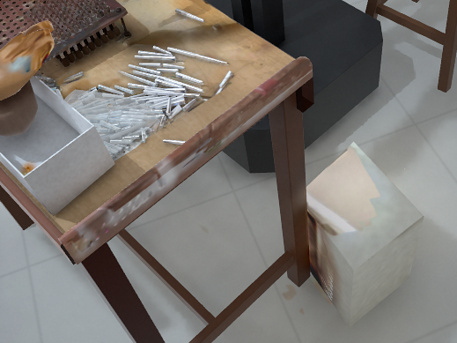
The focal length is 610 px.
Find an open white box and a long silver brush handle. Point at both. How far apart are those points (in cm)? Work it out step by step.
Open white box: pixel (55, 150), depth ≈ 97.6 cm
Long silver brush handle: pixel (175, 50), depth ≈ 109.7 cm
Difference in the image plane ≈ 24.9 cm
Depth difference = 109.7 − 97.6 = 12.1 cm
Straight-line distance = √(difference in the image plane² + depth difference²) = √(24.9² + 12.1²) = 27.7 cm
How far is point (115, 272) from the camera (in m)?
1.00
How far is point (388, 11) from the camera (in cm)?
205.2
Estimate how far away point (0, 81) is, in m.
0.87
